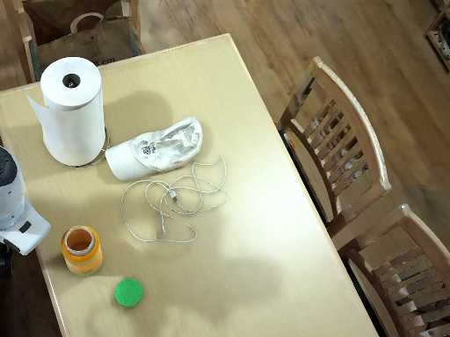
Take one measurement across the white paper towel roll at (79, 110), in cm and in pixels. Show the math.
True size ≈ 16.5 cm
Endpoints: (41, 125), (102, 102)
Apparent size = √((102 - 41)² + (125 - 102)²) = 65 px
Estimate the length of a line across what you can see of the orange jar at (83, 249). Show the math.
True size ≈ 8.5 cm
Endpoints: (63, 254), (100, 246)
Apparent size = √((100 - 63)² + (254 - 246)²) = 38 px
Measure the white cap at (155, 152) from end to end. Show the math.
True size ≈ 27.0 cm
Endpoints: (111, 169), (202, 135)
Apparent size = √((202 - 111)² + (169 - 135)²) = 97 px
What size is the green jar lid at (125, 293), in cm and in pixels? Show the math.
True size ≈ 7.0 cm
Endpoints: (114, 293), (142, 293)
Apparent size = 142 - 114 = 28 px
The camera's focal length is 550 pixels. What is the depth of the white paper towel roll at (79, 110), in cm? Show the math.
Distance = focal length · true size / apparent size = 550 · 16.5 / 65 = 139.6 cm
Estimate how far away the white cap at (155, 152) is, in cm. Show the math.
Distance = focal length · true size / apparent size = 550 · 27.0 / 97 = 153.1 cm
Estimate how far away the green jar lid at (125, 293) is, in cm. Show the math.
Distance = focal length · true size / apparent size = 550 · 7.0 / 28 = 137.5 cm
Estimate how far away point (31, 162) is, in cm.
151.0
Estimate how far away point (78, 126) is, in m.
1.344
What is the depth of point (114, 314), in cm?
138.8
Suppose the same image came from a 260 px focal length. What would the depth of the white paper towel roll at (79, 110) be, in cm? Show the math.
Distance = focal length · true size / apparent size = 260 · 16.5 / 65 = 66.0 cm
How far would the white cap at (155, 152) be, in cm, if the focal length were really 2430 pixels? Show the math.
Distance = focal length · true size / apparent size = 2430 · 27.0 / 97 = 676.4 cm
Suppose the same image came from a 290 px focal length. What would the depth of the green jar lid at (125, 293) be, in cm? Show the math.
Distance = focal length · true size / apparent size = 290 · 7.0 / 28 = 72.5 cm
